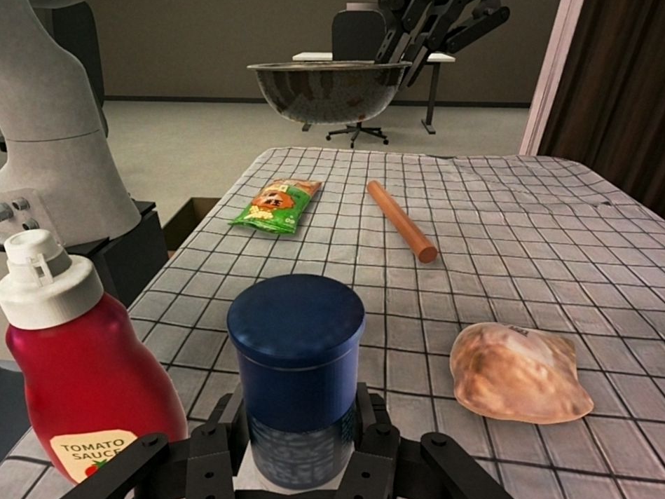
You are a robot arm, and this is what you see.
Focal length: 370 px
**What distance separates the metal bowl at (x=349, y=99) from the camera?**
Approx. 27 centimeters

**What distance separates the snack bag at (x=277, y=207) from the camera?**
Approx. 55 centimeters

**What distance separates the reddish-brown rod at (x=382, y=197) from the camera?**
Approx. 60 centimeters

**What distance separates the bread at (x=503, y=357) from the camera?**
Approx. 29 centimeters

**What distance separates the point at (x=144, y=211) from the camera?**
Approx. 59 centimeters

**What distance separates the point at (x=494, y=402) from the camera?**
Approx. 27 centimeters

